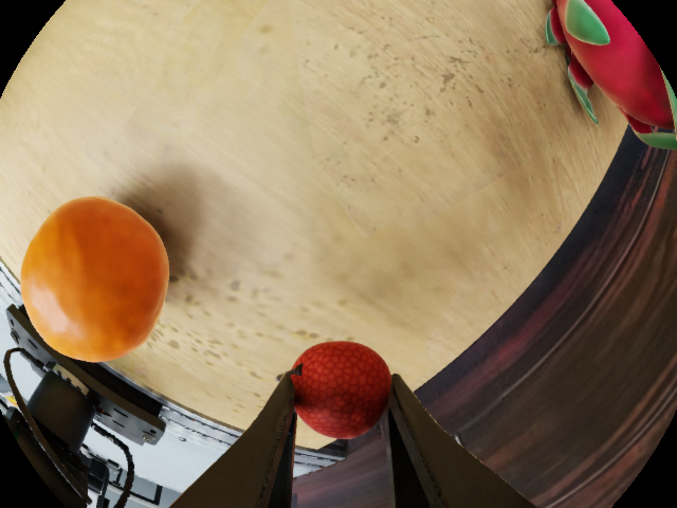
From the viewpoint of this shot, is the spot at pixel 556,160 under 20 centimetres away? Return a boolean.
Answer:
true
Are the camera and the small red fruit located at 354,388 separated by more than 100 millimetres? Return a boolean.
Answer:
false
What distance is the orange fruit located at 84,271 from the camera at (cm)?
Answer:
approximately 5.3 centimetres
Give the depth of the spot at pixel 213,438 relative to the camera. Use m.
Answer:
approximately 0.211 metres
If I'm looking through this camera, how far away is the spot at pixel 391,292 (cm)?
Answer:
approximately 14.2 centimetres
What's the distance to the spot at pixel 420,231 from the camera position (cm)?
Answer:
approximately 12.7 centimetres
